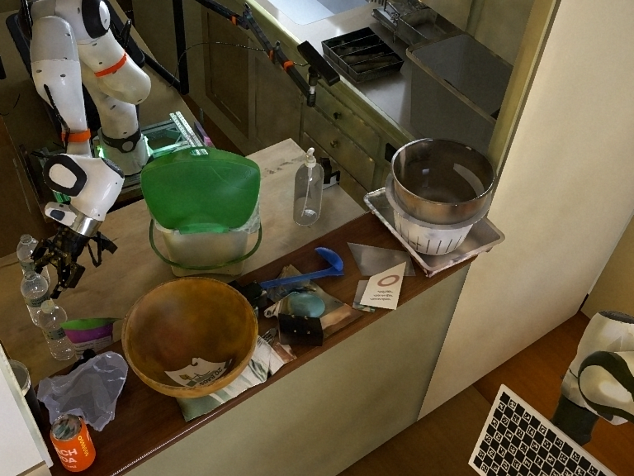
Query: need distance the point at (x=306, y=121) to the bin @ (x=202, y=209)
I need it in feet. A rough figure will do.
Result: 4
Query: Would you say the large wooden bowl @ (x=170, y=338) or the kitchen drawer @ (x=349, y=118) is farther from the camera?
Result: kitchen drawer
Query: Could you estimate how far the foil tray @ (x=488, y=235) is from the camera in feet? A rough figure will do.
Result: 6
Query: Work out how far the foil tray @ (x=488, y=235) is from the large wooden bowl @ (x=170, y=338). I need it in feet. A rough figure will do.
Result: 3
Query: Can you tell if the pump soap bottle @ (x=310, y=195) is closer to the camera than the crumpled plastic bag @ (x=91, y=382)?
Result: nope
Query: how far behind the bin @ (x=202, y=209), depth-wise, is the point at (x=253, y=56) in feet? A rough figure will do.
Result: 5
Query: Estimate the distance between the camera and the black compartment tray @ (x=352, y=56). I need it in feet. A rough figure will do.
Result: 9
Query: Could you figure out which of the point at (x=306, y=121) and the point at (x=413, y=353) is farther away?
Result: point at (x=306, y=121)
